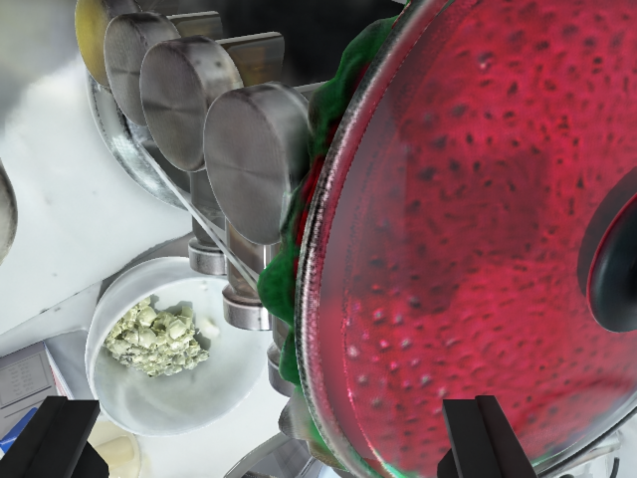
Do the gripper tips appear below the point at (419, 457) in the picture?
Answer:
No.
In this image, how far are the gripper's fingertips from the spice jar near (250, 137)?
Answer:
~73 mm.
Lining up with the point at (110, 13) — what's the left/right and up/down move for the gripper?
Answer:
84 mm left, then 74 mm up.
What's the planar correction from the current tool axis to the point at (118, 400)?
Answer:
126 mm left, then 188 mm down.
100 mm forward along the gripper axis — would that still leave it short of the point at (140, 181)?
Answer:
Yes.
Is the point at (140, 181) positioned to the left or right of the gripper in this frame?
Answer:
Left.
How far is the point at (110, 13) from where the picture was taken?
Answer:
~335 mm.
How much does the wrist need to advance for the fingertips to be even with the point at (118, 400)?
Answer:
~265 mm.
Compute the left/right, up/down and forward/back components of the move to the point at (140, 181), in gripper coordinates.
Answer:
99 mm left, then 34 mm down, then 276 mm forward.
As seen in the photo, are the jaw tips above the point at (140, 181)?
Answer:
No.
